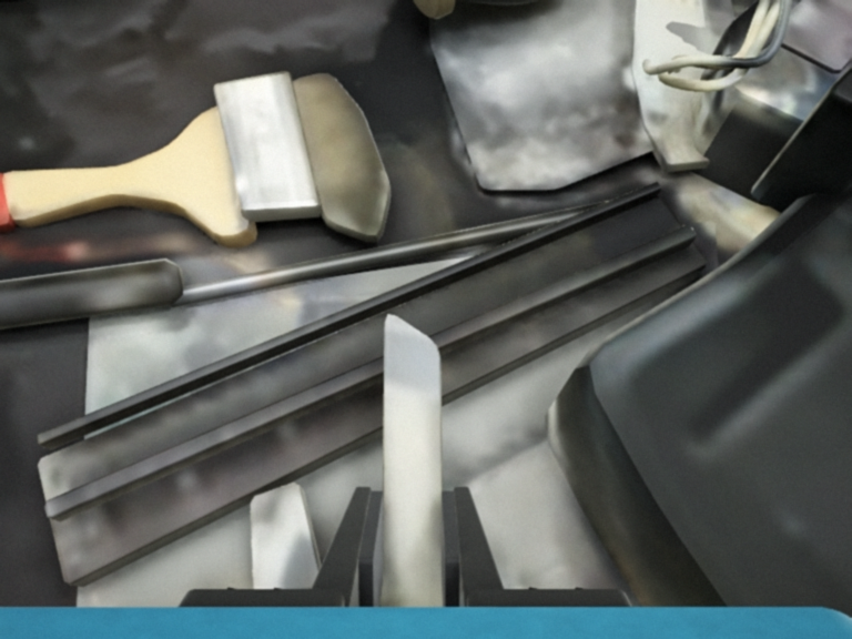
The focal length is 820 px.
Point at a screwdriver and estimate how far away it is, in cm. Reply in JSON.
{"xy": [127, 284], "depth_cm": 29.3}
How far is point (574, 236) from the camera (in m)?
0.31
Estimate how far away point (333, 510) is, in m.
0.28
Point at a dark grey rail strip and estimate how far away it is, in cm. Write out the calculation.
Location: (474, 324)
Edge pixels: (47, 517), (668, 206)
Size in pixels = sqrt((668 - 47)**2 + (517 - 206)**2) = 695 px
Physical size ~ 23.8 cm
Distance from the camera = focal length * physical size / size in pixels = 820 * 23.8 / 695 = 28.1 cm
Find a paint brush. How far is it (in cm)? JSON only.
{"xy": [229, 178], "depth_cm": 31.5}
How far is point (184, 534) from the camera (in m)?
0.27
